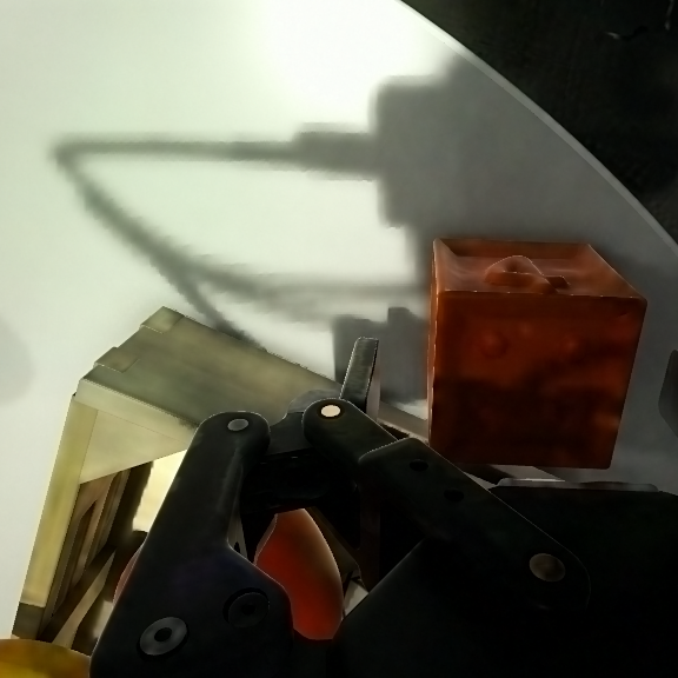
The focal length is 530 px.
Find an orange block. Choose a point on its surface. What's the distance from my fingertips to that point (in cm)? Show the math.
Where the fingertips would meet: at (515, 352), depth ≈ 17.1 cm
Orange block: at (511, 352), depth ≈ 14.4 cm
Ahead = object depth - fingertip depth = 14.4 - 17.1 = -2.7 cm
Right of the fingertips ≈ -0.6 cm
Down from the fingertips ≈ -0.1 cm
Total distance = √(ahead² + right² + down²) = √((-2.7)² + (-0.6)² + (-0.1)²) = 2.8 cm
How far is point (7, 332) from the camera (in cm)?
20.2
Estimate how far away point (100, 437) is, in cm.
15.7
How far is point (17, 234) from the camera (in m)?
0.185
